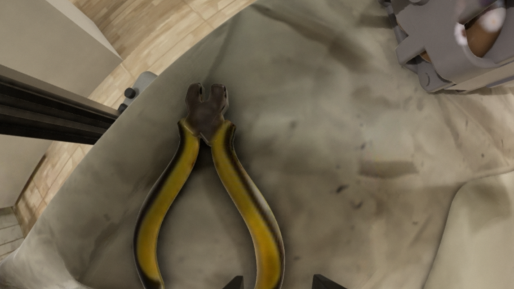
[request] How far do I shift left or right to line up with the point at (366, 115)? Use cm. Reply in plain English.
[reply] Relative to the jaws, the side-to-side position of the point at (366, 115) is 4.4 centimeters to the right.
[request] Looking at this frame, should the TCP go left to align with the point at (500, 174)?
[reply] No.
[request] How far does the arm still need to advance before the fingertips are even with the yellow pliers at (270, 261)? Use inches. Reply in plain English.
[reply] In the pointing direction, the distance still to close between the jaws and the yellow pliers at (270, 261) is 0.2 inches.
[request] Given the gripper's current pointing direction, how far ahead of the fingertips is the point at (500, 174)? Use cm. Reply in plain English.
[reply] In the pointing direction, the distance still to close between the jaws and the point at (500, 174) is 2.5 centimeters.
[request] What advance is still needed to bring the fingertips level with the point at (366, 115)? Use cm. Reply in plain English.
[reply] Along the gripper's pointing direction, the point at (366, 115) lies ahead of the fingertips by 2.9 centimeters.
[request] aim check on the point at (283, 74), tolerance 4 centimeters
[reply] No.
